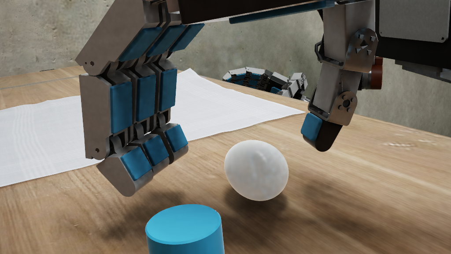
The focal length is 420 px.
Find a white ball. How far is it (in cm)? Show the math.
Location: (245, 169)
Edge pixels: (224, 170), (288, 170)
Span in pixels = 288 - 224 = 64 px
Physical span ≈ 5.0 cm
Distance from the camera = focal length × physical span / span in pixels = 420 × 5.0 / 64 = 32.8 cm
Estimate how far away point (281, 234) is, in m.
0.29
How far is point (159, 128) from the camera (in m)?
0.34
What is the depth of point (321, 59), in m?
0.33
